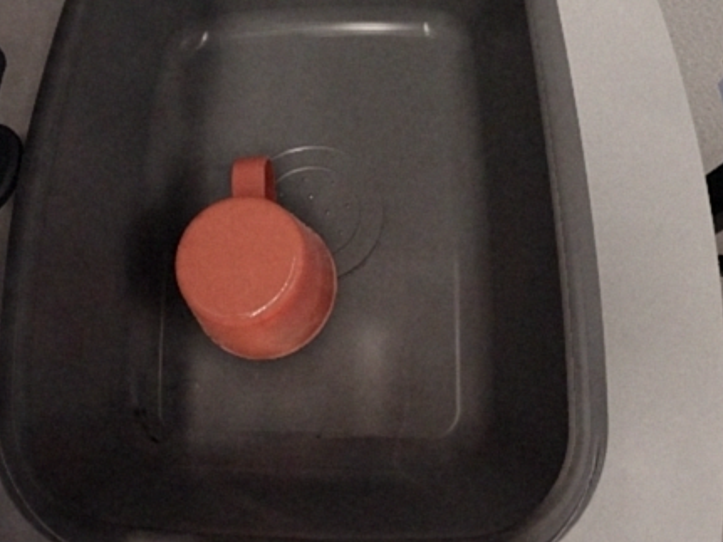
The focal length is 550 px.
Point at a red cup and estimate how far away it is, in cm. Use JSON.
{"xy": [265, 286], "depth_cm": 16.7}
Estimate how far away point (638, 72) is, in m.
0.151
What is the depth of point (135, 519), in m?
0.144
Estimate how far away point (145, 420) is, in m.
0.204
